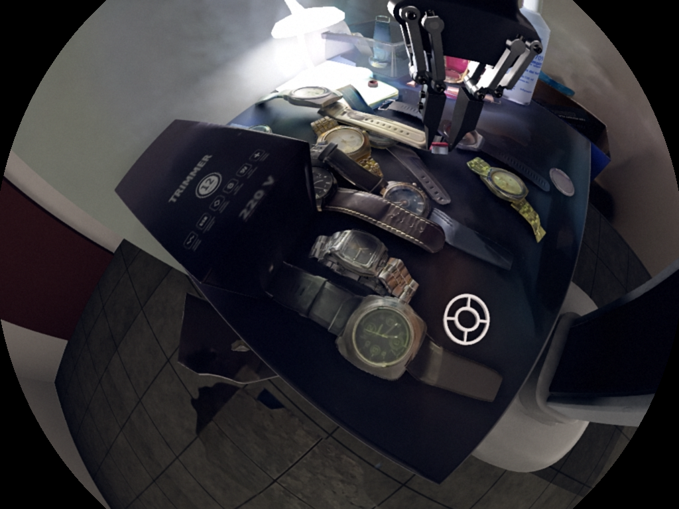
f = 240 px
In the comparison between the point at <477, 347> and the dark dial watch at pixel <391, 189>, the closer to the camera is the point at <477, 347>.
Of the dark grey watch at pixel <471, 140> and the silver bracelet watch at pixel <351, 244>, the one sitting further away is the dark grey watch.
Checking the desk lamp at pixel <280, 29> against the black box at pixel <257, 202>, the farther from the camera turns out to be the desk lamp.
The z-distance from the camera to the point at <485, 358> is 14.9 cm.
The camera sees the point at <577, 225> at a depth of 17.6 cm.
